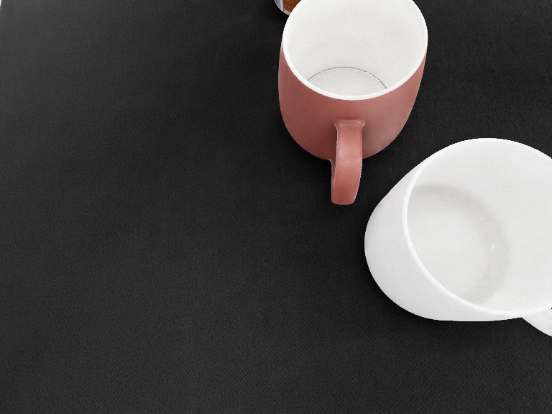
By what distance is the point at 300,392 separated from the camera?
0.227 meters

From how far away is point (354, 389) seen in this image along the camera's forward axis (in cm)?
22.5

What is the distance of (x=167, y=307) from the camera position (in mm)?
250

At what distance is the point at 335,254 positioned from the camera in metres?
0.248

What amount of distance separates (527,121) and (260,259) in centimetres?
22.2

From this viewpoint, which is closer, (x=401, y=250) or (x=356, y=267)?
(x=401, y=250)

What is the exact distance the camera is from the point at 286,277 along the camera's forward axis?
0.811 ft

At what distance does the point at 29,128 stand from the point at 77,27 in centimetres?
10.6

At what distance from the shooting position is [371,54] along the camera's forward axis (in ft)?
0.846

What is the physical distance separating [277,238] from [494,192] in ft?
0.469

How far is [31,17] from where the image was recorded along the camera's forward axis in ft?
1.099

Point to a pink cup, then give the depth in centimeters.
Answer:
(323,106), 19.0 centimeters

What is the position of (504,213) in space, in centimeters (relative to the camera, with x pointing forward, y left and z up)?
(21.9, -14.4, -0.4)

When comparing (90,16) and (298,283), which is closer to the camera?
(298,283)

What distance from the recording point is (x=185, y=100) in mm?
293

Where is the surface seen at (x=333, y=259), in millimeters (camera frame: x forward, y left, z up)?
(247, -41, -37)

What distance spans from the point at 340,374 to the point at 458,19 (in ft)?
0.956

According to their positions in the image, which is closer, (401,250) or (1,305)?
(401,250)
